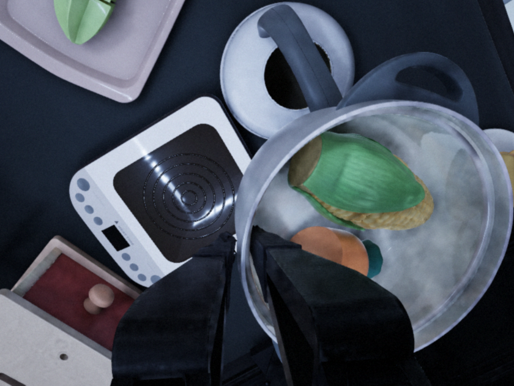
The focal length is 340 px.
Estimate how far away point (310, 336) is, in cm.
7.2
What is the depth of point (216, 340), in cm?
10.9
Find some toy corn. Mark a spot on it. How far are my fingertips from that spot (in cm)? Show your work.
Where the fingertips would meet: at (242, 237), depth ≈ 14.8 cm
Toy corn: at (356, 199), depth ≈ 14.1 cm
Forward = object depth - fingertip depth = 14.1 - 14.8 = -0.7 cm
Right of the fingertips ≈ 4.7 cm
Down from the fingertips ≈ -1.7 cm
Total distance = √(forward² + right² + down²) = √((-0.7)² + 4.7² + (-1.7)²) = 5.0 cm
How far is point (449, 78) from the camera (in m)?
0.132
